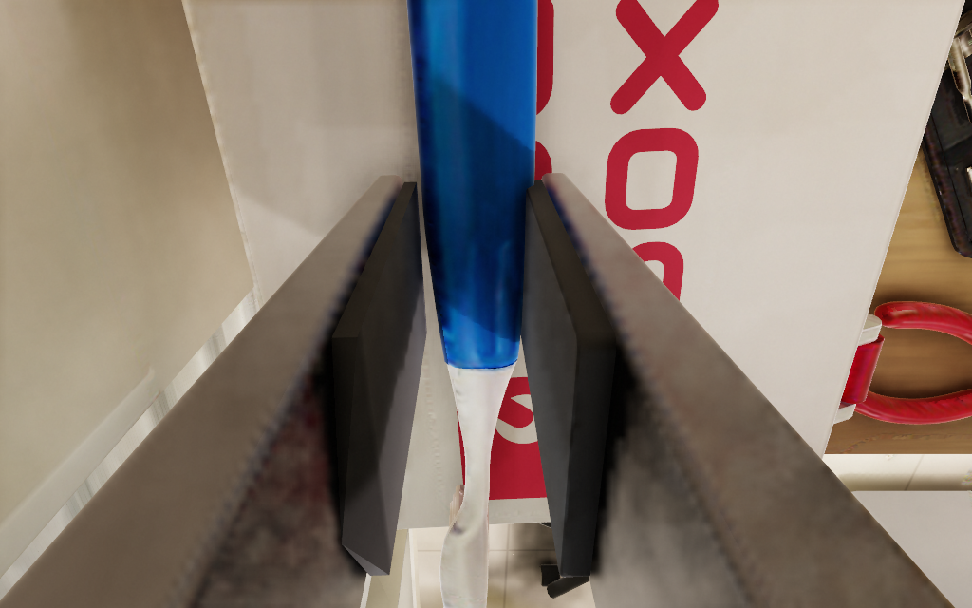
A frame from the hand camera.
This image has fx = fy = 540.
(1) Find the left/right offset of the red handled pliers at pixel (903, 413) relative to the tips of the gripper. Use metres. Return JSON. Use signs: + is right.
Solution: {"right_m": 0.158}
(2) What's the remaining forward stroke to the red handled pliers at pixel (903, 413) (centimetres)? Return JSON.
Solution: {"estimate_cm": 6.8}
